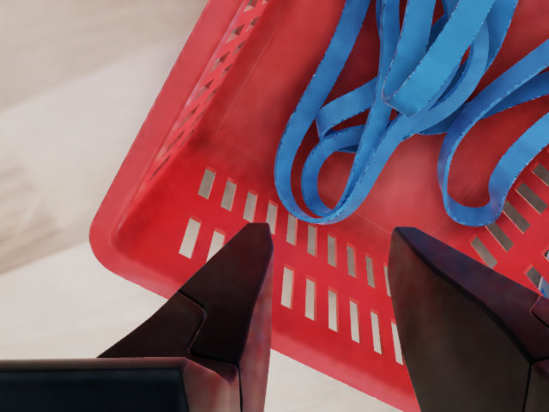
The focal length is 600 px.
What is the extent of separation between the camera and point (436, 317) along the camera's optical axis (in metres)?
0.086

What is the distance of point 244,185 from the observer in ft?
0.573

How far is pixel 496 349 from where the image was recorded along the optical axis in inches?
2.67

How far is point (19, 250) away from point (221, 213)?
7.7 cm

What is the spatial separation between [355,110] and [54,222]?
10.0cm

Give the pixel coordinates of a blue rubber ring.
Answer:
(377, 159)

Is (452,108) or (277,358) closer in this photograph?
(452,108)

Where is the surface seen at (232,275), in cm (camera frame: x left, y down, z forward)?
(0.6, 1.0, 8.2)

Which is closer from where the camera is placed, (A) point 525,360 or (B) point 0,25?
(A) point 525,360

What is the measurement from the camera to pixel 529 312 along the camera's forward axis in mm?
70

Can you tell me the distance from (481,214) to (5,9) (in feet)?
0.478

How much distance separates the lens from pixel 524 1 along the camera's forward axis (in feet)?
0.525

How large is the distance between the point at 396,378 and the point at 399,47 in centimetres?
7.9

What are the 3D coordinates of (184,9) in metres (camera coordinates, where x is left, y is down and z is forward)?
(0.024, -0.053, 0.160)

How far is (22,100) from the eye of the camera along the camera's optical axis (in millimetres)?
170

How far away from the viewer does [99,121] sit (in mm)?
174

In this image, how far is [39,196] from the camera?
184mm

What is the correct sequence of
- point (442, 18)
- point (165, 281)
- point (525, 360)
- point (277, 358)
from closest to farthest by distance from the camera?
1. point (525, 360)
2. point (165, 281)
3. point (442, 18)
4. point (277, 358)
